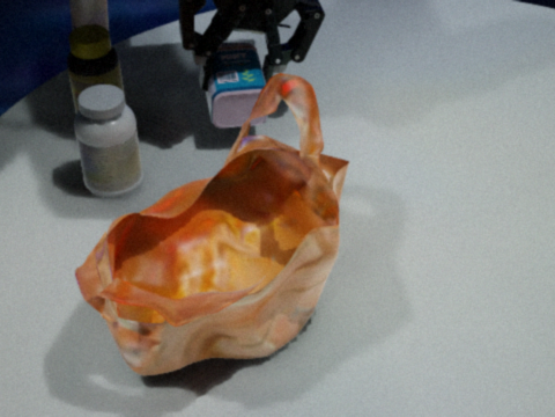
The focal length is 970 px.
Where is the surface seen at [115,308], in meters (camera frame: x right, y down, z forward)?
(-0.123, 0.075, 0.736)

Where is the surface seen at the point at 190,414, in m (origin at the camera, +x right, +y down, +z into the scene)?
(-0.066, 0.154, 0.732)

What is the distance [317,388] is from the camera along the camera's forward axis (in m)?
0.75

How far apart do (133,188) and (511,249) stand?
0.36 metres

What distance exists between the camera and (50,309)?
32.07 inches

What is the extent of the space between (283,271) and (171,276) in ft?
0.51

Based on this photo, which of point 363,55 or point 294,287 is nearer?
point 294,287

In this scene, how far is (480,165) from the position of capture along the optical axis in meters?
0.95

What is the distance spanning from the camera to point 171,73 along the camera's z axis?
3.555 feet

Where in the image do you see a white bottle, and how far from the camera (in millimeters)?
[117, 172], 903 millimeters

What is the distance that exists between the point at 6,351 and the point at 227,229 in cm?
21.3

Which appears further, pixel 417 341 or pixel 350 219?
pixel 350 219

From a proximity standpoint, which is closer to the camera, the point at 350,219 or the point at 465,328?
the point at 465,328

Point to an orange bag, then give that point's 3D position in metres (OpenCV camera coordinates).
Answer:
(197,275), at (-0.069, 0.057, 0.835)

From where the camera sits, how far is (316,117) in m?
0.79

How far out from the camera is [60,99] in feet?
3.44

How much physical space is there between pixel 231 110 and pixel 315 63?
189mm

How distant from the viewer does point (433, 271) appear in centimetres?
84.3

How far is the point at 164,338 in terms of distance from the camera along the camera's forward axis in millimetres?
724
